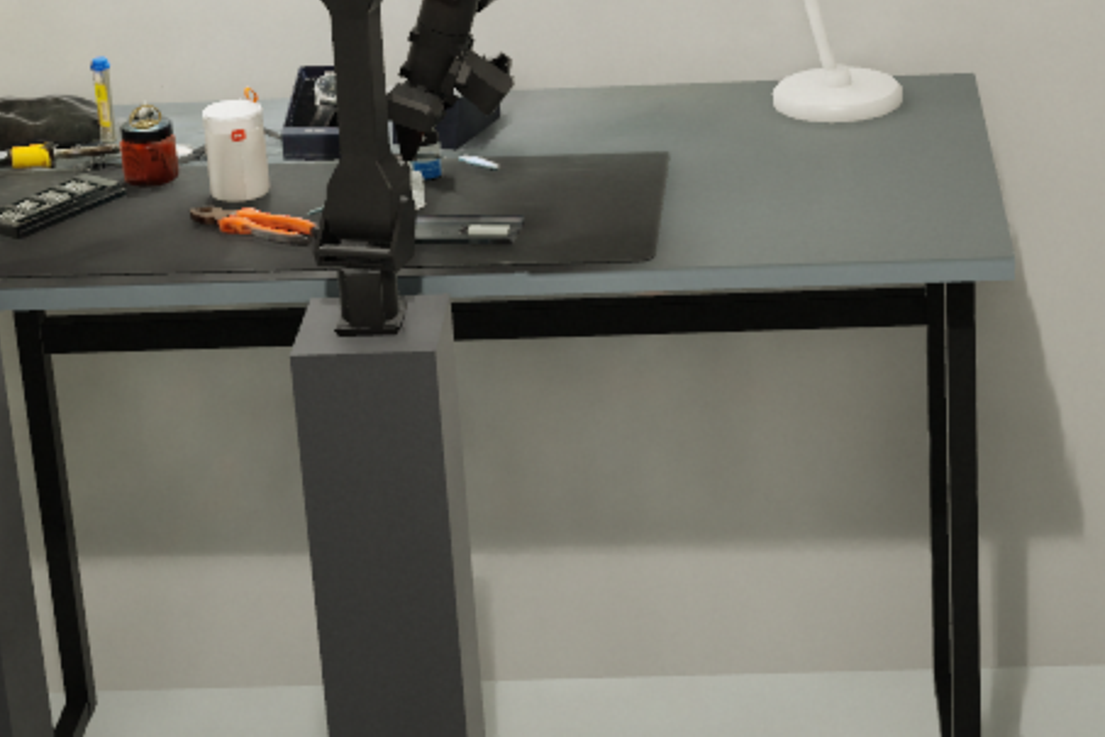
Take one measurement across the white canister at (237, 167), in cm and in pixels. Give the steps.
Physical size ≈ 9.1 cm
Edges: (232, 119), (241, 199)
Size in pixels = √((241 - 232)² + (199 - 119)²) = 81 px
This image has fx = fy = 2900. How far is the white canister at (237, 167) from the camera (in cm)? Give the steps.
Distance from the camera = focal length × physical size / size in pixels = 2900 × 9.1 / 81 = 325.8 cm
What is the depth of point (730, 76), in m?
3.472
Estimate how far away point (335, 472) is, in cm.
281.1
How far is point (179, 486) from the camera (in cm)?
368.7
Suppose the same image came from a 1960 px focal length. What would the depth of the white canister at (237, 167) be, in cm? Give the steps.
Distance from the camera = focal length × physical size / size in pixels = 1960 × 9.1 / 81 = 220.2 cm
